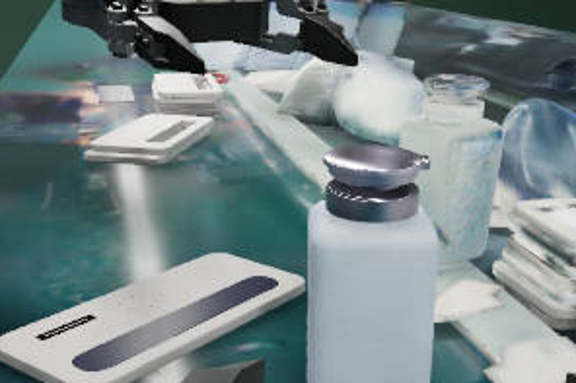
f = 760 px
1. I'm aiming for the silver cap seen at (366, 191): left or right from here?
Left.
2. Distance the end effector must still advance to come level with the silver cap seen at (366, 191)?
82 mm.
